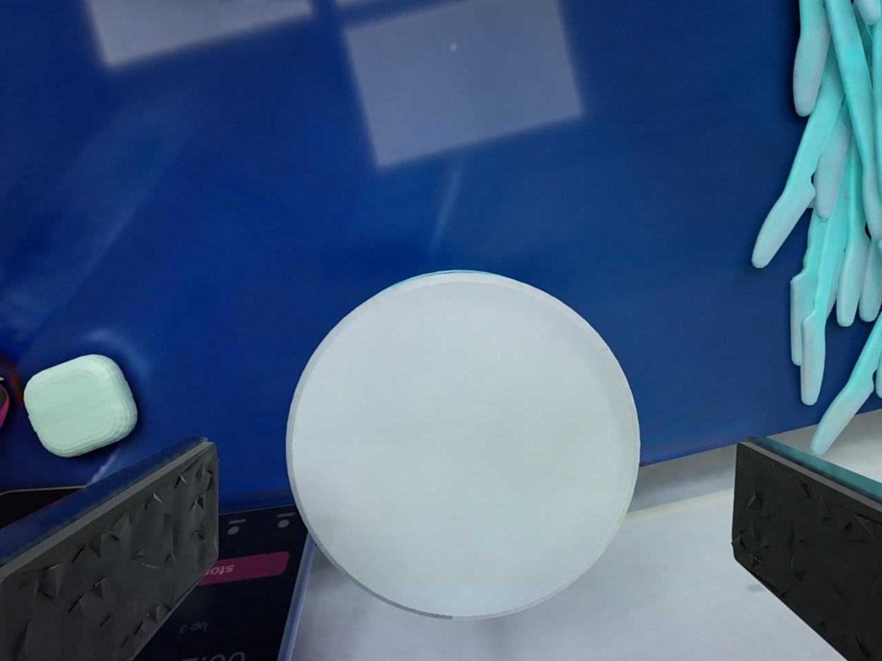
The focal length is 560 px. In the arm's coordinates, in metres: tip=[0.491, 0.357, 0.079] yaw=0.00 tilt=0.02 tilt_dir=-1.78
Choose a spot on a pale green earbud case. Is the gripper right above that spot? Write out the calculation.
Pale green earbud case: at (92, 420)
Where the gripper would land: (470, 460)
Offset right in the image ≈ -0.169 m
Offset up in the image ≈ -0.023 m, after correcting for the viewing angle (in raw pixels, the point is above the landing spot)
Image right, in the arm's axes = (cos(yaw), sin(yaw)) = (cos(0.00), sin(0.00)) = (1.000, 0.000)
Image up, in the arm's axes = (-sin(yaw), cos(yaw)) = (0.000, 1.000)
Move = offset right * image right + offset up * image up = -0.169 * (1.000, 0.000) + (-0.023) * (0.000, 1.000) = (-0.169, -0.023) m
New position = tip + move = (0.491, 0.357) + (-0.169, -0.023) = (0.322, 0.334) m
Distance to move = sqrt((-0.169)^2 + (-0.023)^2) = 0.171 m
Lined up (within 0.02 m)? 0.171 >= 0.02, so no
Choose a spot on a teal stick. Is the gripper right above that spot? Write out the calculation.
Teal stick: at (855, 54)
Where the gripper would land: (470, 460)
Offset right in the image ≈ 0.176 m
Offset up in the image ≈ 0.140 m
Image right, in the arm's axes = (cos(yaw), sin(yaw)) = (cos(0.00), sin(0.00)) = (1.000, 0.000)
Image up, in the arm's axes = (-sin(yaw), cos(yaw)) = (0.000, 1.000)
Move = offset right * image right + offset up * image up = 0.176 * (1.000, 0.000) + 0.140 * (0.000, 1.000) = (0.176, 0.140) m
New position = tip + move = (0.491, 0.357) + (0.176, 0.140) = (0.667, 0.497) m
Distance to move = sqrt(0.176^2 + 0.140^2) = 0.225 m
Lined up (within 0.02 m)? 0.225 >= 0.02, so no
